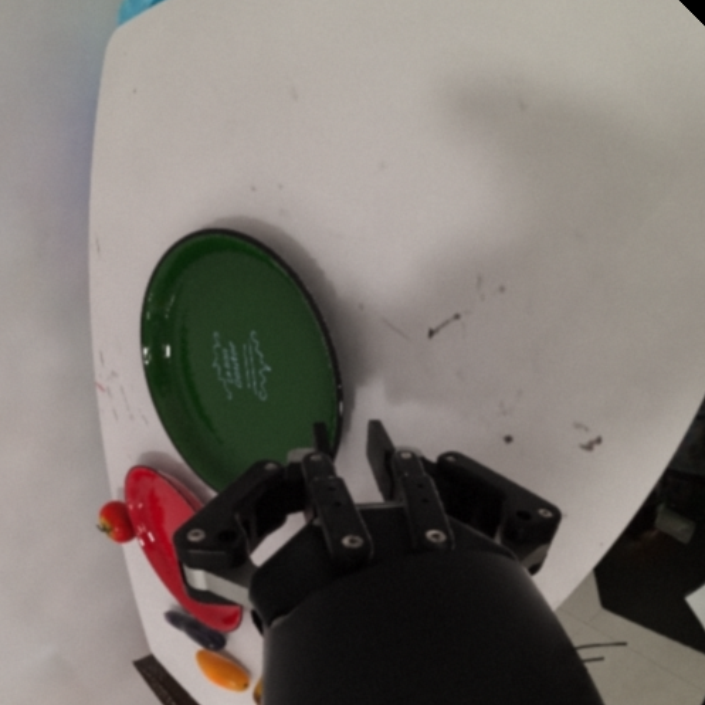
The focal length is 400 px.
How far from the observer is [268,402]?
0.298 metres

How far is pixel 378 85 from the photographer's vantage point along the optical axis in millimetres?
203

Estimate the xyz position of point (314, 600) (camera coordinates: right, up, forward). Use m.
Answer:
(-0.006, -0.049, 0.068)

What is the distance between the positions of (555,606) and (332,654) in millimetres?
228

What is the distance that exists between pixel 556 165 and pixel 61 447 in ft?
3.082

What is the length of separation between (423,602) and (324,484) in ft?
0.243

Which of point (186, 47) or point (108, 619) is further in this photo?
point (108, 619)

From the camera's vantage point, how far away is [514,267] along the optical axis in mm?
191

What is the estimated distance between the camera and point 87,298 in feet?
2.159

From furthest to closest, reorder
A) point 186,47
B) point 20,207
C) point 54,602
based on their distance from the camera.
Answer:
point 54,602, point 20,207, point 186,47

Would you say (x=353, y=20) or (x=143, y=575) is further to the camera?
(x=143, y=575)

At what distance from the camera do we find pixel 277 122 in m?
0.244

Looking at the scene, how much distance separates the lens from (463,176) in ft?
0.636

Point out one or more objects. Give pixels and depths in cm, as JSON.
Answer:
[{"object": "yellow orange mango", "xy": [230, 681], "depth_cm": 42.9}]

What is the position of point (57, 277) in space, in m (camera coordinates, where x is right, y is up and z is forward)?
(-0.529, 0.165, 0.588)

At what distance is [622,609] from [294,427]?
0.714 m

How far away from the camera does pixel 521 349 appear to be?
0.646 feet

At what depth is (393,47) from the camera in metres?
0.191
